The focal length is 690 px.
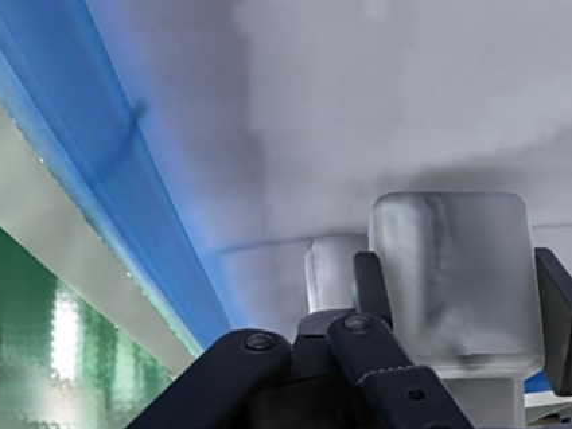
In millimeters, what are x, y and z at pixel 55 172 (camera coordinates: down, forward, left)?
(-7, 111, 39)

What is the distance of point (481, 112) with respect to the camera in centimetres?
14.0

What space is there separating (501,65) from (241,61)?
0.05 metres

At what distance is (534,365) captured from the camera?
145 mm

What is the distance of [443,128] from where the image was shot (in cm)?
14.6

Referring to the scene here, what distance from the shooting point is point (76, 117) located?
4.07 inches

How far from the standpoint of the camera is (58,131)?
0.10m

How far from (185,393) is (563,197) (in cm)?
12.5

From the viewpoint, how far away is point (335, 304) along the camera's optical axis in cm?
18.7

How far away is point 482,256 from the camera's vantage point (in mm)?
154

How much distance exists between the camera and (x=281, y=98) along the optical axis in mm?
133

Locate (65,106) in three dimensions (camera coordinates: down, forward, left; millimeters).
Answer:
(-16, 99, 33)

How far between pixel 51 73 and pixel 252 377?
0.187ft

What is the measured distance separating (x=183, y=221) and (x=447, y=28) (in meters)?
0.08

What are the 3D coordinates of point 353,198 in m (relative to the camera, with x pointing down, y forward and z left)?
(-0.004, 0.177, -0.017)

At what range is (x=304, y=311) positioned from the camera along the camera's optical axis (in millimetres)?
273

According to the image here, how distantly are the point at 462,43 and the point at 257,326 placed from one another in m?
0.18

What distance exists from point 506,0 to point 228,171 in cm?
7.4
